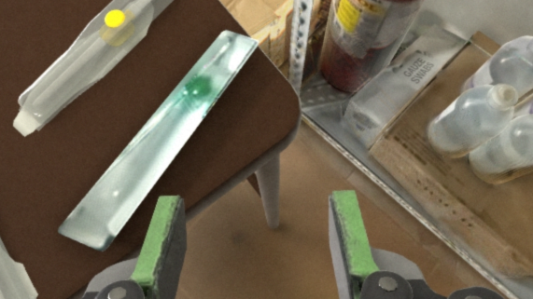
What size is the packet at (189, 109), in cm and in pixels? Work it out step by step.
Actual size: about 14.1 cm
Edges: (79, 242), (250, 37)
Size in the image = sqrt((250 - 79)^2 + (242 - 37)^2) = 267 px
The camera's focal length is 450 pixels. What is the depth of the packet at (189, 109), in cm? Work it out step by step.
Distance = focal length * actual size / size in the image = 450 * 14.1 / 267 = 23.8 cm
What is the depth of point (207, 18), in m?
0.29
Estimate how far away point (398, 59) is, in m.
0.88
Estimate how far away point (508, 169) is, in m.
0.67
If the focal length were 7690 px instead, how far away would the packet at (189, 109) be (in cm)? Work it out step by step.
Distance = focal length * actual size / size in the image = 7690 * 14.1 / 267 = 406.1 cm
